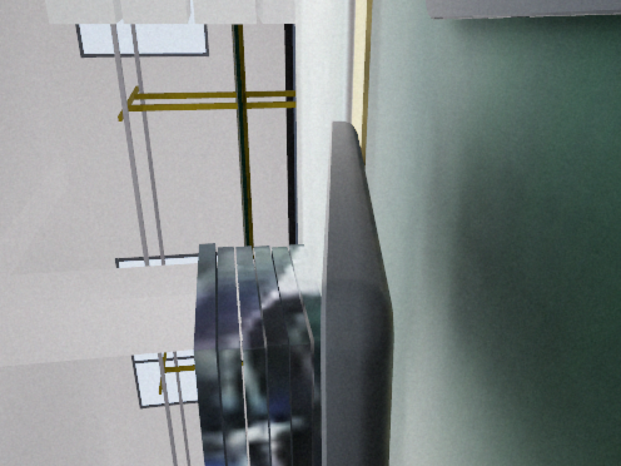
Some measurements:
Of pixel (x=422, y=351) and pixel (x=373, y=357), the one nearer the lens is pixel (x=373, y=357).
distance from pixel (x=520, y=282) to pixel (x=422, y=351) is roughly 5 in
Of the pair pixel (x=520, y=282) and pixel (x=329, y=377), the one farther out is pixel (x=520, y=282).
